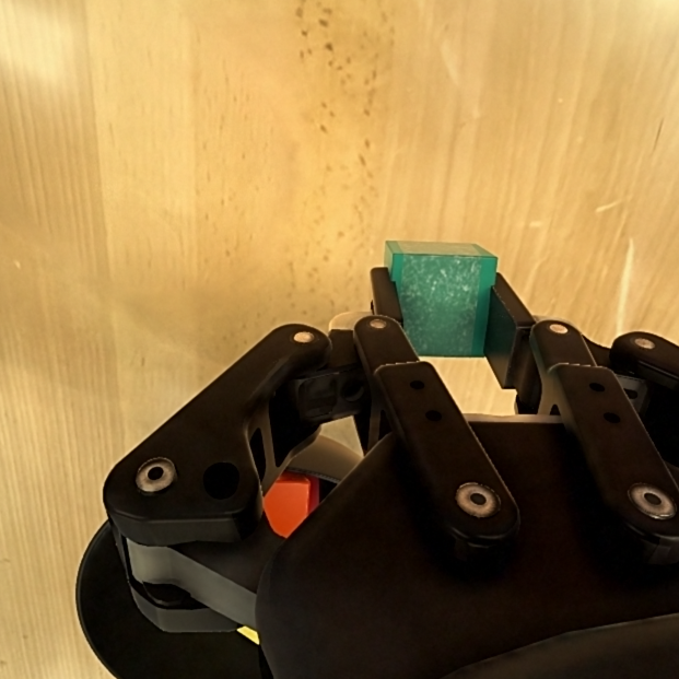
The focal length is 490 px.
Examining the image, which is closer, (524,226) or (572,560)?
(572,560)

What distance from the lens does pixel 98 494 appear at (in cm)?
29.6

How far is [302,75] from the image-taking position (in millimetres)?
206

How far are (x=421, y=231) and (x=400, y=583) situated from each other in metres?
0.190

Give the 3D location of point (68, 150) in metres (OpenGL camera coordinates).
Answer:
(-0.121, 0.085, -0.219)

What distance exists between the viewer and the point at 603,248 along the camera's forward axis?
0.773 feet

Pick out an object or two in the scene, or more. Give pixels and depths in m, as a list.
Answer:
- teal block [456, 273]: 0.146 m

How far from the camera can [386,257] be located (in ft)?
0.525

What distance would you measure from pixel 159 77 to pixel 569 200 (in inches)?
7.61

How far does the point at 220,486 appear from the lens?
0.072m

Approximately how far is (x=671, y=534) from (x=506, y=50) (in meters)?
0.205

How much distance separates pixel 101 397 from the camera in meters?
0.270

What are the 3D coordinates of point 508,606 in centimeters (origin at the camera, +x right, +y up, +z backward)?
(2.1, -3.3, -6.3)

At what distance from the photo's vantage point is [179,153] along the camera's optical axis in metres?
0.220

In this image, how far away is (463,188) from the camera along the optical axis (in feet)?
0.737

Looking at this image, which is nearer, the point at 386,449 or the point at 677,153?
the point at 386,449

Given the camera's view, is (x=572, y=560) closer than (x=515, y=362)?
Yes

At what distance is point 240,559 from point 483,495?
0.037 m
